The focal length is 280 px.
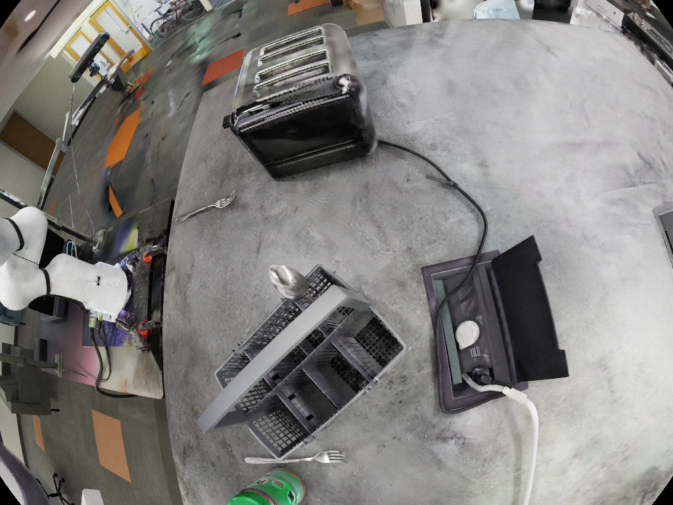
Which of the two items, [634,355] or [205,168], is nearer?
[634,355]

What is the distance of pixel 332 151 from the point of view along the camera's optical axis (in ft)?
1.629

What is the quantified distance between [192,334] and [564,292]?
693mm

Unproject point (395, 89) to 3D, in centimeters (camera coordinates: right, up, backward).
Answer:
(14.0, 38.6, -57.4)

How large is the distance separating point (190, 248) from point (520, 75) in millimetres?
924

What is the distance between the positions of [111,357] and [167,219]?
48.4 centimetres

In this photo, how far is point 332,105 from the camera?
1.288 feet

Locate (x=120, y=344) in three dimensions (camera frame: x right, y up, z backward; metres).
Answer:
(-0.640, -0.274, -0.620)

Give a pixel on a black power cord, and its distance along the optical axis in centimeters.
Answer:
[453, 184], 44.6 centimeters

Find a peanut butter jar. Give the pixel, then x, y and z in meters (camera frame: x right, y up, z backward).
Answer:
[280, 479], at (-0.087, -0.351, -0.324)

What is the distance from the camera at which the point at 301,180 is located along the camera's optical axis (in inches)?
21.62

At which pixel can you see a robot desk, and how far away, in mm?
(140, 246), 714 mm

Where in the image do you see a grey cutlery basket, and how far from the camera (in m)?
(283, 396), 0.318 m

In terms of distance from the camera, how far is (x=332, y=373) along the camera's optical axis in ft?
1.250

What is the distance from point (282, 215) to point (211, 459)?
517 millimetres

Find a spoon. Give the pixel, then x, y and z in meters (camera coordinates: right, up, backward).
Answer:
(288,285), at (-0.057, -0.038, -0.322)

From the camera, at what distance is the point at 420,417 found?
13.83 inches

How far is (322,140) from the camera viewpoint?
46.6cm

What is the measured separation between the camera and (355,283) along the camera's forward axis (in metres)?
0.449

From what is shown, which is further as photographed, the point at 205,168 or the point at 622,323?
the point at 205,168

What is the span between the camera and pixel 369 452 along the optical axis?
1.151ft

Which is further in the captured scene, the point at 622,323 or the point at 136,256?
the point at 136,256
